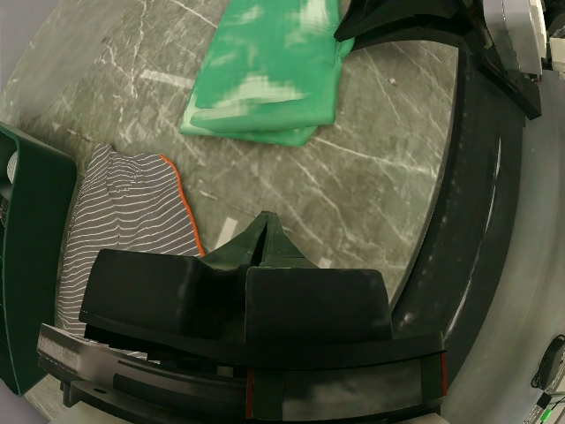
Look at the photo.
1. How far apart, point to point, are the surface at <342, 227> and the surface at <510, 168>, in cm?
23 cm
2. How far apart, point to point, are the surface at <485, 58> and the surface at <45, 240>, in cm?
52 cm
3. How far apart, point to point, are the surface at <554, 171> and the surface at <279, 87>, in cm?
42 cm
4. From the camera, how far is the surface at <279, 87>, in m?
0.18 m
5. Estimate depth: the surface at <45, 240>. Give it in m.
0.16 m
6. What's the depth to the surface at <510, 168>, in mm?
199 mm
